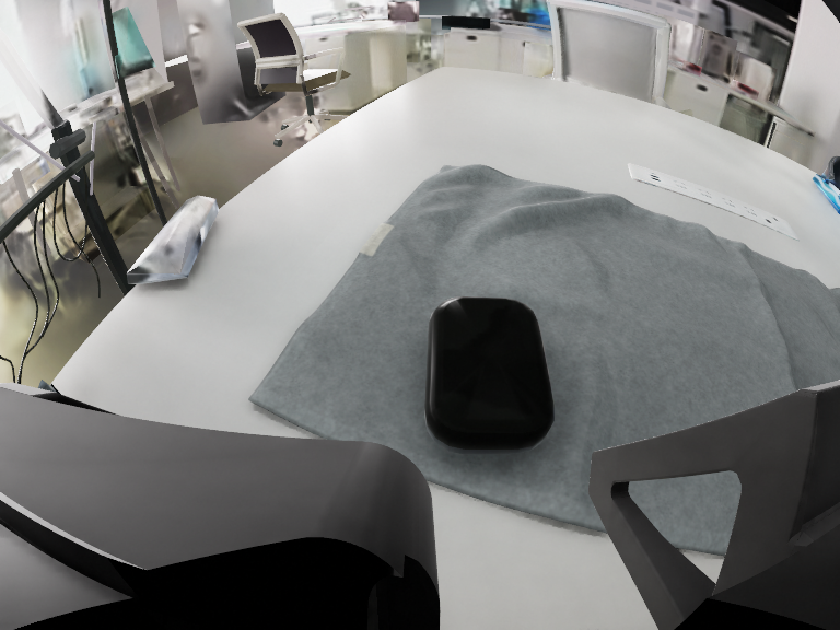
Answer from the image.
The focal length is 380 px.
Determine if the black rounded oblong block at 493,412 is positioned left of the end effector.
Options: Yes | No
No
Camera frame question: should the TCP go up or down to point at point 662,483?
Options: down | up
down
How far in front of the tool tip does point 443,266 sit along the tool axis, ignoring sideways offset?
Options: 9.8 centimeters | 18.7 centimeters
18.7 centimeters
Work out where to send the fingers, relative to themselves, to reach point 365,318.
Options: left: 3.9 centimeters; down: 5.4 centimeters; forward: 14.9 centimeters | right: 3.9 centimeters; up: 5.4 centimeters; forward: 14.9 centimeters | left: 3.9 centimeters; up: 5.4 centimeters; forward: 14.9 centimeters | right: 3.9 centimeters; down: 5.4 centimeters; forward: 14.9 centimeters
left: 3.9 centimeters; up: 5.4 centimeters; forward: 14.9 centimeters
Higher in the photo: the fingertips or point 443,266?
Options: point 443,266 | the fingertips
point 443,266
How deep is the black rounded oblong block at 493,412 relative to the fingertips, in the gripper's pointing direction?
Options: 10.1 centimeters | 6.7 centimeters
6.7 centimeters
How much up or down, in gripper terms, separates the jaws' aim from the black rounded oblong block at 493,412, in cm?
up: 0.7 centimeters
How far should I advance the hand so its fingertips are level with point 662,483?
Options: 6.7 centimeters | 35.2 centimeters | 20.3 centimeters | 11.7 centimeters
6.7 centimeters
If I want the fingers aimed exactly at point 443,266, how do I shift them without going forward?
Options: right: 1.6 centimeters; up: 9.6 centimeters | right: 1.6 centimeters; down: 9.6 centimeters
right: 1.6 centimeters; up: 9.6 centimeters
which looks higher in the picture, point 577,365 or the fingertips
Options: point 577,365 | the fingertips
point 577,365
